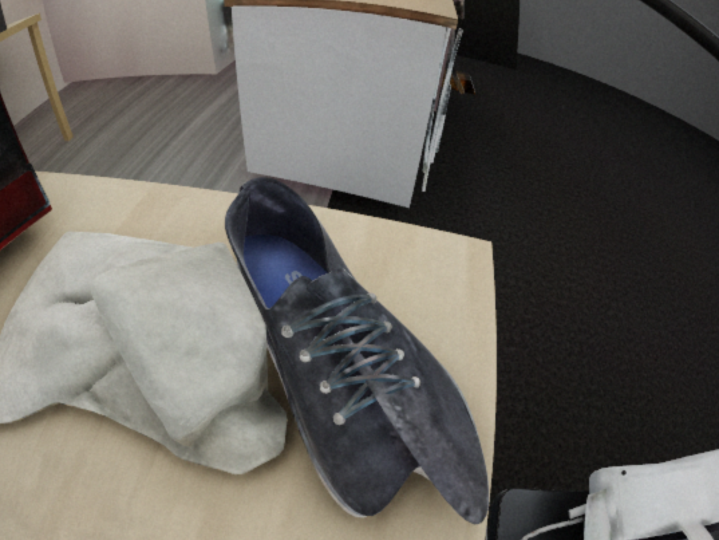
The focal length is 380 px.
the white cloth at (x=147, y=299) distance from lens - 145 mm
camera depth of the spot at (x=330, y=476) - 159 mm
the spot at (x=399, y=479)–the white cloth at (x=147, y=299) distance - 140 mm
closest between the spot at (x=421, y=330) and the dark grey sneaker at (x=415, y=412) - the dark grey sneaker at (x=415, y=412)
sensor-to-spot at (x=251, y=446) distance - 172 mm
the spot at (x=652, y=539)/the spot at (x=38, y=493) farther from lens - the spot at (x=652, y=539)
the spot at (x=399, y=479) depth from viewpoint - 160 mm
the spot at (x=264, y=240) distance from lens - 264 mm
